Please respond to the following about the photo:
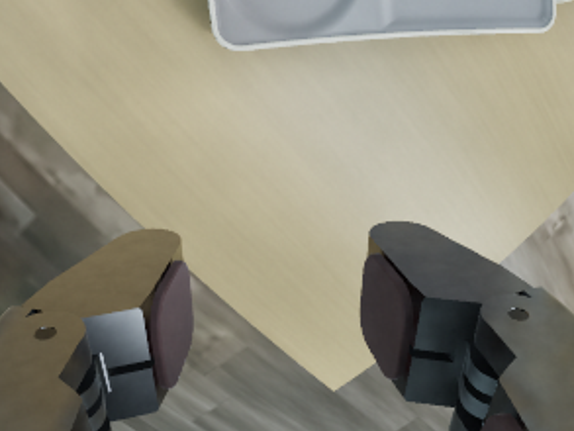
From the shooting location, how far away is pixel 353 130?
0.40 meters

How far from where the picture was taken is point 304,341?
0.48m

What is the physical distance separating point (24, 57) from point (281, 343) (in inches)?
14.67

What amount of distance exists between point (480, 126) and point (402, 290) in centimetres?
35.8

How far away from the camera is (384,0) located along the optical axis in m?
0.28

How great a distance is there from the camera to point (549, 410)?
6.5cm

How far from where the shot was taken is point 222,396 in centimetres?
149.4

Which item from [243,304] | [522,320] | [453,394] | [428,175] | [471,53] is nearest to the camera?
[522,320]

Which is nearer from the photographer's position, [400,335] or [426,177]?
[400,335]

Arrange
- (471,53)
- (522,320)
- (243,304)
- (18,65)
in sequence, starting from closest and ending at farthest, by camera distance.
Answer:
(522,320)
(18,65)
(471,53)
(243,304)

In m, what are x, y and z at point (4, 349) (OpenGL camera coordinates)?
(-0.054, -0.028, -0.078)

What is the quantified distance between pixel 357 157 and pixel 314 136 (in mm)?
45

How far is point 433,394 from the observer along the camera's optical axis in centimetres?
11.2

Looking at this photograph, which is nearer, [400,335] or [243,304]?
[400,335]

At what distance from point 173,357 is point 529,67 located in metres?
0.43

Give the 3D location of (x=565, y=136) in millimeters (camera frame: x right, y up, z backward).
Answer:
(299, 76, -435)

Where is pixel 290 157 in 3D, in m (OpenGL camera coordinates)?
(0.003, 0.050, -0.402)

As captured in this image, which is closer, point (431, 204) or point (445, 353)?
point (445, 353)

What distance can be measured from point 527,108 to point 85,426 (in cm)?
46.3

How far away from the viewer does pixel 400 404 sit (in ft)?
5.35

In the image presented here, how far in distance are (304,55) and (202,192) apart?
0.482 feet

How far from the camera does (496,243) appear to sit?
0.47 m

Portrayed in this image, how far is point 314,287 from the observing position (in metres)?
0.46
